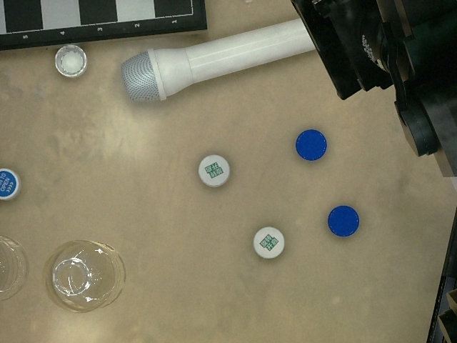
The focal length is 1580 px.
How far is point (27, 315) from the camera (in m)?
1.505
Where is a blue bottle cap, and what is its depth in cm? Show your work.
Pixel: (307, 151)
Opposite edges: (299, 134), (321, 156)
Apparent size = √((321 − 299)² + (156 − 134)²) = 31 px
True size ≈ 3.0 cm
Distance from the camera = focal length × true size ÷ apparent size = 1580 × 3.0 ÷ 31 = 152.9 cm
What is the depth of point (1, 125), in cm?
151.6
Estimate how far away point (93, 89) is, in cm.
151.7
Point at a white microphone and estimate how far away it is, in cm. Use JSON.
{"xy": [221, 58], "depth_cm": 147.8}
